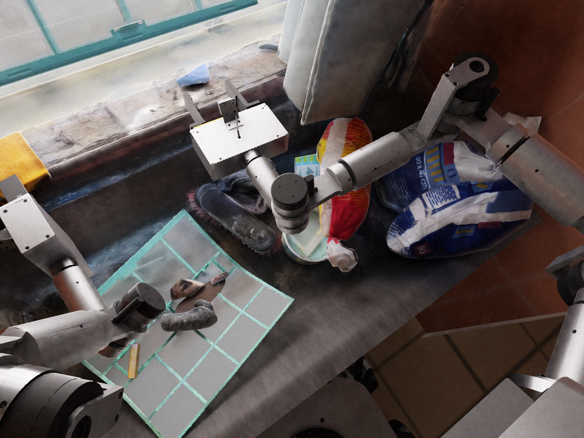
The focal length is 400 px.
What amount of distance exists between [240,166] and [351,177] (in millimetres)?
195

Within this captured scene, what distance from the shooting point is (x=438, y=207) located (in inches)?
32.39

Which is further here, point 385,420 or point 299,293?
point 385,420

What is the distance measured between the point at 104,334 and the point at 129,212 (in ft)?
1.321

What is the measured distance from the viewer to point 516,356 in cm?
170.3

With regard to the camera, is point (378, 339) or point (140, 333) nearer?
point (140, 333)

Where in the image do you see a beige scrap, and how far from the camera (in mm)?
[181, 291], 804 mm

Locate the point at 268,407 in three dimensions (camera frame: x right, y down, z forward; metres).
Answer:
(-0.039, 0.316, 0.676)

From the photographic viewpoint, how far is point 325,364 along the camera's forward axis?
28.38 inches

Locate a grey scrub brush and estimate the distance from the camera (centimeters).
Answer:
(213,198), 85.0 centimeters

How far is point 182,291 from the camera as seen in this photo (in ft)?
2.644

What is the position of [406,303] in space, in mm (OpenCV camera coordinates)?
(227, 167, 796)

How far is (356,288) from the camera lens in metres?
0.865

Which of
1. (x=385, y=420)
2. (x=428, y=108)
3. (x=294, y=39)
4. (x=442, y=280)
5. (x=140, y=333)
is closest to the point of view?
(x=140, y=333)

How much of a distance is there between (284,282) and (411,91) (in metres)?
0.564

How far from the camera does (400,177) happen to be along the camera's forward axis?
0.922m

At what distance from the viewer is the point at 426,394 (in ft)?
5.172

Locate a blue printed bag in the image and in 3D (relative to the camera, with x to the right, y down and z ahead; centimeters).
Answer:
(486, 220), at (38.5, 0.3, 80.0)

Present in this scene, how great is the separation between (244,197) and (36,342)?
1.831 feet

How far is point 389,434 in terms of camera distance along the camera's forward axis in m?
1.210
